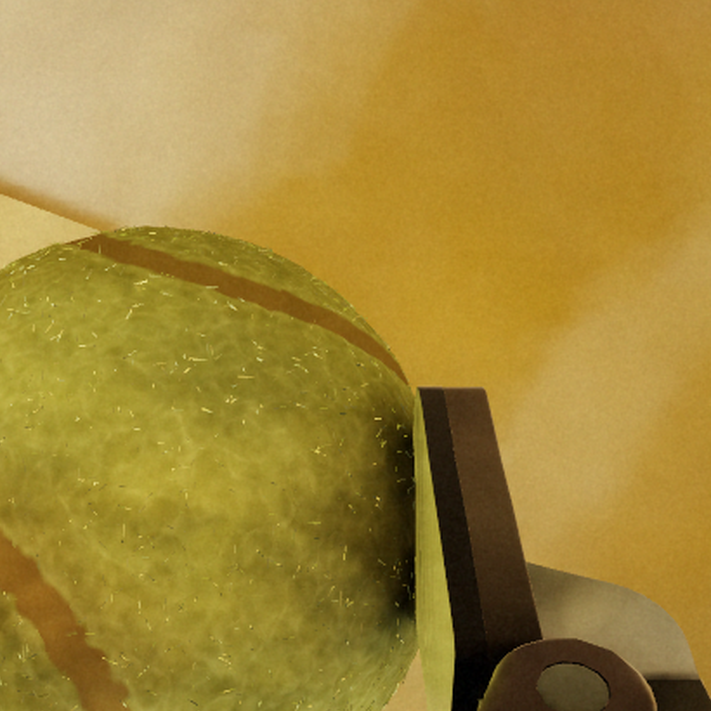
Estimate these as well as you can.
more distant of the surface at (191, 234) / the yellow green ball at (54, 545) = surface at (191, 234)
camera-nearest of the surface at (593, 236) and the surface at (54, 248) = surface at (54, 248)
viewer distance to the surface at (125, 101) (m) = 0.260
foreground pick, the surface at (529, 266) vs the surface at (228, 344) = surface at (228, 344)
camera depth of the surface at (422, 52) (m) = 0.267
